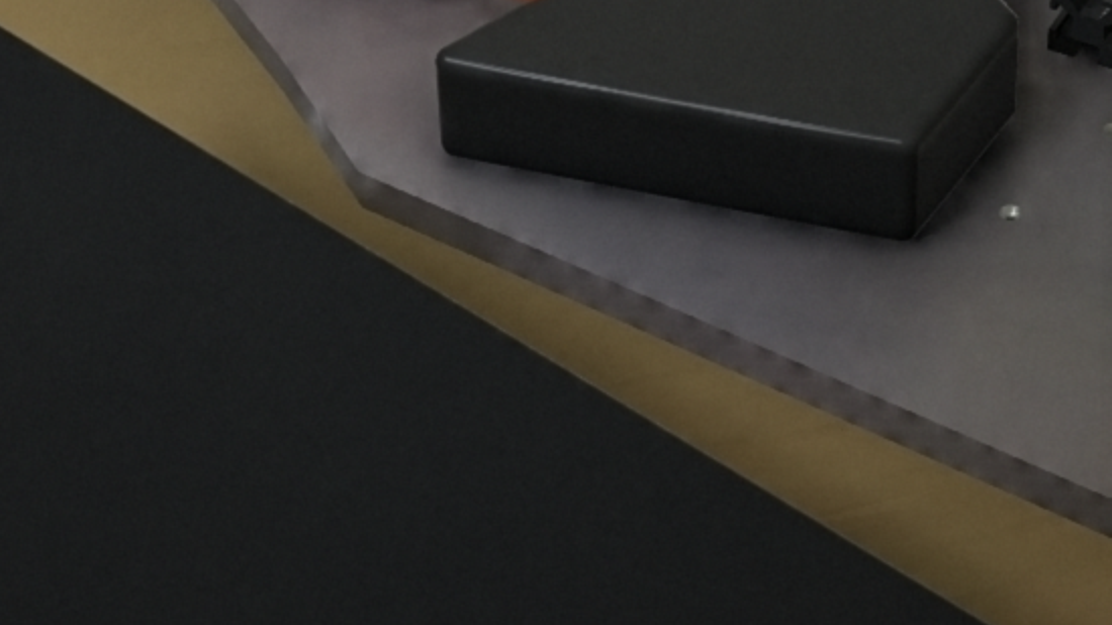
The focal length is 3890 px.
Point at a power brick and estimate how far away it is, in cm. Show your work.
Position in the image: (577, 83)
Opposite edges: (505, 13), (1014, 110)
Span in pixels = √((1014 − 505)² + (110 − 13)²) = 518 px
Real span ≈ 12.2 cm
Depth = focal length × real span ÷ span in pixels = 3890 × 12.2 ÷ 518 = 91.6 cm
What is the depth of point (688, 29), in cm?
91.3
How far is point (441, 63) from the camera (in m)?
0.913
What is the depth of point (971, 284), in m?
0.880
